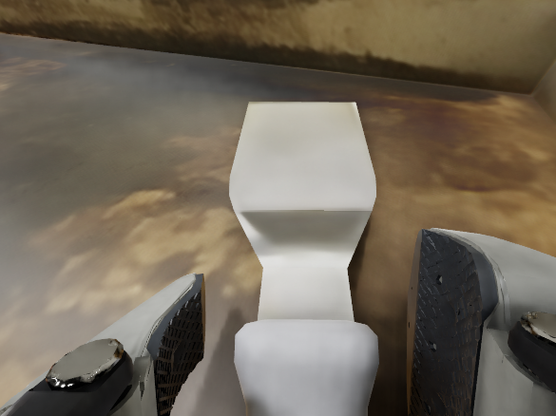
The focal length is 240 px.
> Tell me which way, left or right, the TCP should go for point x=383, y=54.
right
> Under 500 millimetres from my fingertips to point x=279, y=3? Reply YES or NO.
YES
> Point x=383, y=54: still ahead of the fingertips after they advance 300 millimetres in the direction they face? Reply YES or NO.
NO
> What's the image-vertical offset of point x=383, y=54 from the gripper's line in the wrist camera?
up by 169 millimetres
